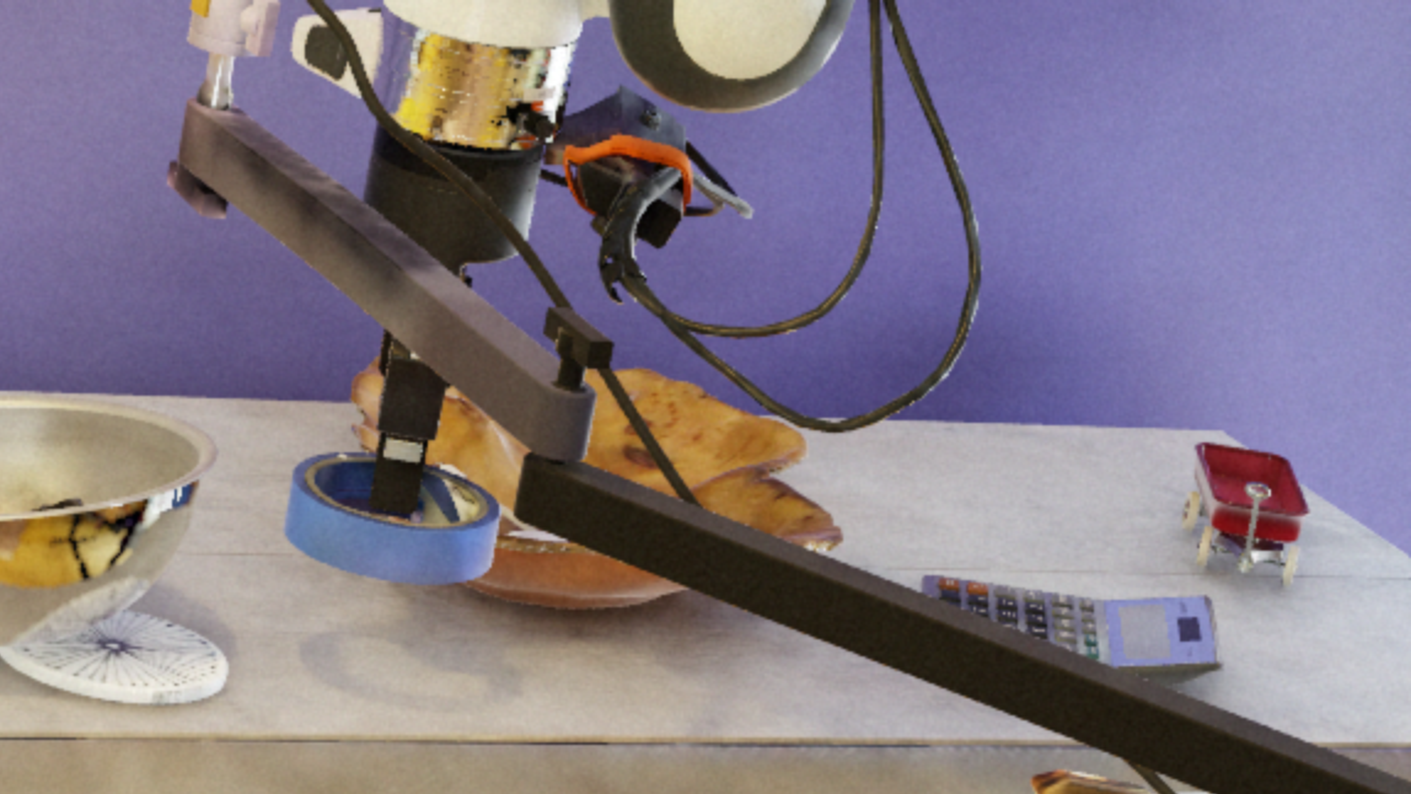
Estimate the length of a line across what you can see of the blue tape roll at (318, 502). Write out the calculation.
True span ≈ 9.4 cm
Edges: (288, 497), (496, 542)
Span in the image = √((496 - 288)² + (542 - 497)²) = 213 px
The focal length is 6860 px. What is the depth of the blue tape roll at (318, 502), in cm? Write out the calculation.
Distance = focal length × true span / span in the image = 6860 × 9.4 / 213 = 302.7 cm
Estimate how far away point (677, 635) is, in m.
3.21
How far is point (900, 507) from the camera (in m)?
3.46
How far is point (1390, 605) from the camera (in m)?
3.46
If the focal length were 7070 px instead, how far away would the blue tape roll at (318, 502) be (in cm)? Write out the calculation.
Distance = focal length × true span / span in the image = 7070 × 9.4 / 213 = 312.0 cm
